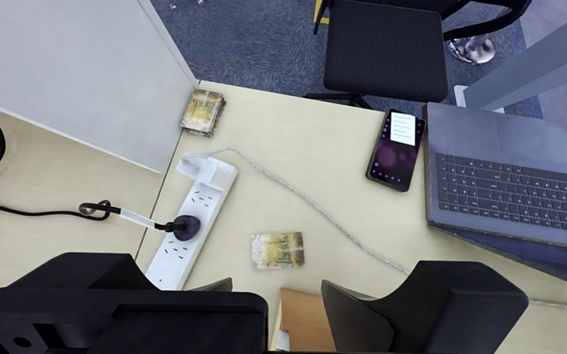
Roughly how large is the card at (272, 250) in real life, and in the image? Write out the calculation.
Real size ~ 8.6 cm
Endpoints: (252, 252), (303, 248)
Size in pixels = sqrt((303 - 252)**2 + (252 - 248)**2) = 51 px
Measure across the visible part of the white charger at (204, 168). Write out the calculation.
Real size ~ 2.9 cm
Endpoints: (199, 181), (208, 161)
Size in pixels = sqrt((208 - 199)**2 + (181 - 161)**2) = 22 px
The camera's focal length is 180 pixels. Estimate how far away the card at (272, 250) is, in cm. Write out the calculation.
Distance = focal length * real size / size in pixels = 180 * 8.6 / 51 = 30.4 cm
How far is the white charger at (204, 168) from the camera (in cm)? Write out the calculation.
Distance = focal length * real size / size in pixels = 180 * 2.9 / 22 = 23.7 cm
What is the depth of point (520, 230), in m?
0.30
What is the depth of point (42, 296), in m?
0.04
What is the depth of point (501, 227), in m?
0.30
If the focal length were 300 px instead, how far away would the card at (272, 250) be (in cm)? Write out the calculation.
Distance = focal length * real size / size in pixels = 300 * 8.6 / 51 = 50.6 cm
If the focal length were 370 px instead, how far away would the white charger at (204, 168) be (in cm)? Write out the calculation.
Distance = focal length * real size / size in pixels = 370 * 2.9 / 22 = 48.8 cm
